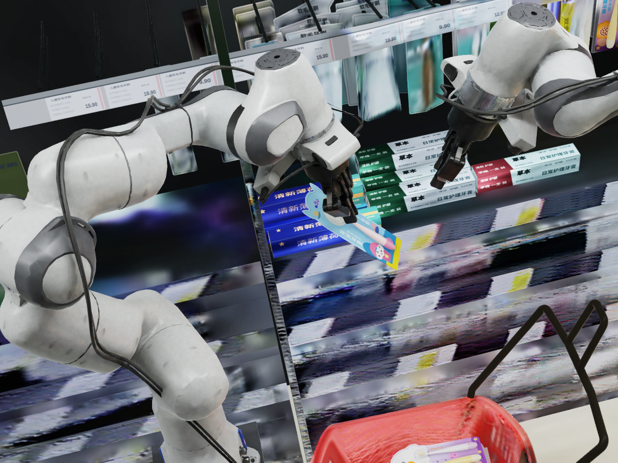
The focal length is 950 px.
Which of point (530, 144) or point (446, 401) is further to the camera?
point (446, 401)

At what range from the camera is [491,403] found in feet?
7.032

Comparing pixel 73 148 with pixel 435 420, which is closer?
pixel 73 148

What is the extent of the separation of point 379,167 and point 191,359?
76.3cm

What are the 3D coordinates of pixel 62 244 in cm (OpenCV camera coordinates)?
(-30.3, 1.6, 116.4)

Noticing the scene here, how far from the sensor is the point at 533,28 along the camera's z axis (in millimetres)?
1385

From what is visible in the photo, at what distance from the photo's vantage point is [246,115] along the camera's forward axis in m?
1.400

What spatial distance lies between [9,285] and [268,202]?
796 mm

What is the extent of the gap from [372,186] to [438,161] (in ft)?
1.176

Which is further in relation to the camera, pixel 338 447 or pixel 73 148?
pixel 338 447

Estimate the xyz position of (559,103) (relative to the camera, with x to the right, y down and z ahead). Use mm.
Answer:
(363, -185, 1374)

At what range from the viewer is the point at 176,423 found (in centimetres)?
151.1

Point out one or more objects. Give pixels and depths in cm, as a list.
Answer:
- red shopping basket (438, 417): 217.4 cm
- red white toothpaste box (564, 157): 199.6 cm

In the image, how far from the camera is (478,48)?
1.793 metres

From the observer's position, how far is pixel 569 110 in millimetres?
1374

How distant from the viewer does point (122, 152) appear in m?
1.244

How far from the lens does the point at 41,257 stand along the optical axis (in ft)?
3.780

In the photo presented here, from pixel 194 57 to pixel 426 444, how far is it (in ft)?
3.422
